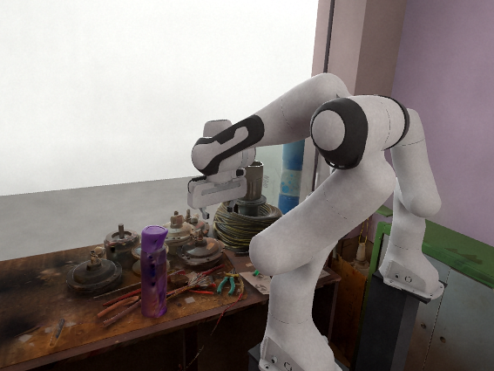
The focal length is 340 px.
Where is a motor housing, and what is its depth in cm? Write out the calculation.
Location: (114, 242)
Edges: (113, 260), (133, 230)
Span in pixels = sqrt((133 - 113)^2 + (260 - 230)^2) = 36 px
True span: about 13.2 cm
Depth = focal length * true span / span in pixels = 340 * 13.2 / 36 = 124.7 cm
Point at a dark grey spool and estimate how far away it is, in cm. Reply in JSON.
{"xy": [245, 209], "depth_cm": 152.0}
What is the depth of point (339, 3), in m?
1.811
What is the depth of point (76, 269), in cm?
115.7
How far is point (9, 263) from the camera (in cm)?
127.0
